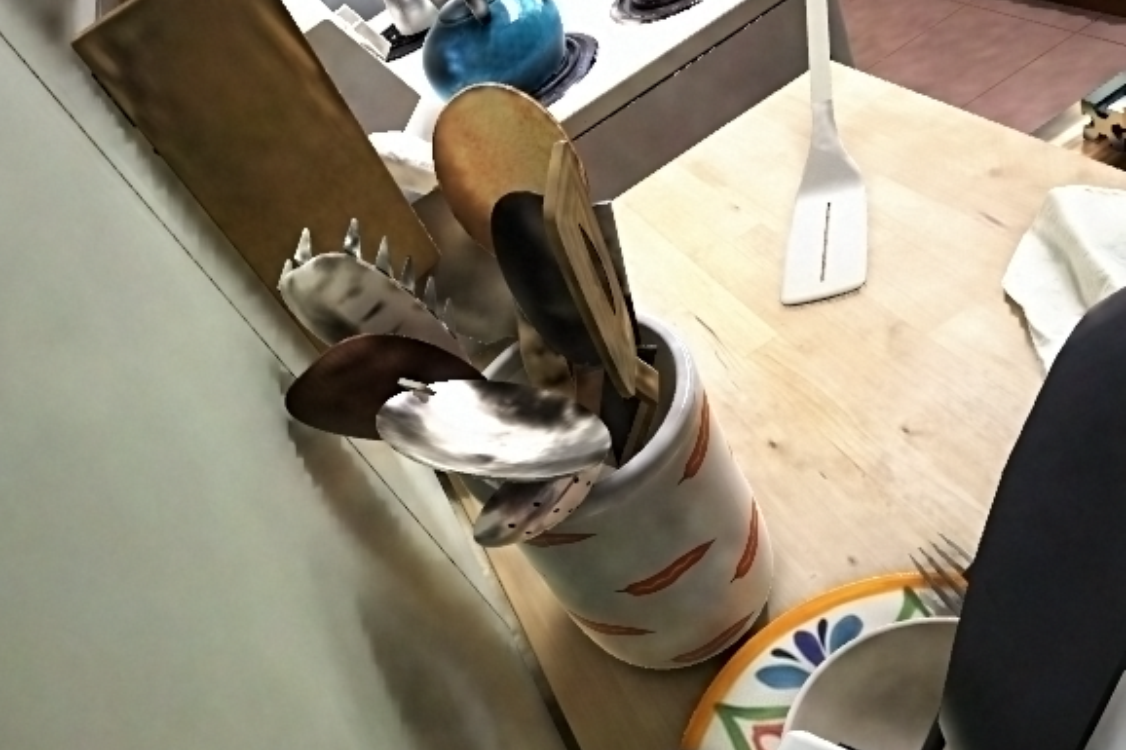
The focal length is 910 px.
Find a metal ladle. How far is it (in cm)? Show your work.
Location: (458, 415)
Edges: (376, 427), (609, 433)
Size in the image = √((609 - 376)² + (433 - 427)²) = 233 px
Actual size ≈ 8.3 cm
Depth = focal length × actual size / size in the image = 910 × 8.3 / 233 = 32.4 cm
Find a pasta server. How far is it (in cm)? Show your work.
Location: (334, 312)
Edges: (294, 255), (465, 351)
Size in the image = √((465 - 294)² + (351 - 255)²) = 196 px
Actual size ≈ 9.5 cm
Depth = focal length × actual size / size in the image = 910 × 9.5 / 196 = 44.1 cm
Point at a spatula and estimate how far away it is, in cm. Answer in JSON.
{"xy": [850, 240], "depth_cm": 72.1}
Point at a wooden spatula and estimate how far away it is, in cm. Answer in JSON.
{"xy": [641, 384], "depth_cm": 45.3}
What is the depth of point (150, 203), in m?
0.407
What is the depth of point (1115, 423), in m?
0.121
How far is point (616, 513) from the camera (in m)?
0.438
